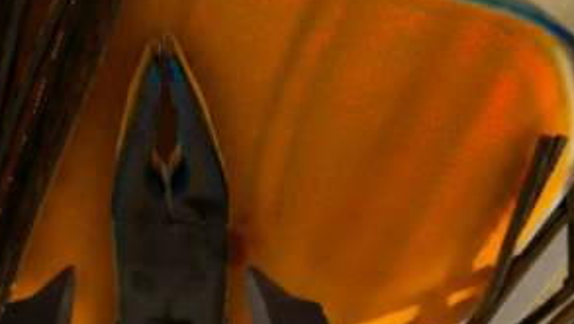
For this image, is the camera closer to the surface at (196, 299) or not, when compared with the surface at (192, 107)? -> no
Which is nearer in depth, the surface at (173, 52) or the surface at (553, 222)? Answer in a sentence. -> Between the surface at (553, 222) and the surface at (173, 52), the nearer to the camera turns out to be the surface at (173, 52).
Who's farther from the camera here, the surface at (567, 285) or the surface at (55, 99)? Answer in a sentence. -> Between the surface at (567, 285) and the surface at (55, 99), the greater distance from the camera belongs to the surface at (567, 285).
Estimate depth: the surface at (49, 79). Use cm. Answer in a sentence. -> The surface at (49, 79) is at a depth of 15.5 cm.
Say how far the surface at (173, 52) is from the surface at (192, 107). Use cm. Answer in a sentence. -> The direct distance between the surface at (173, 52) and the surface at (192, 107) works out to 1.5 cm.
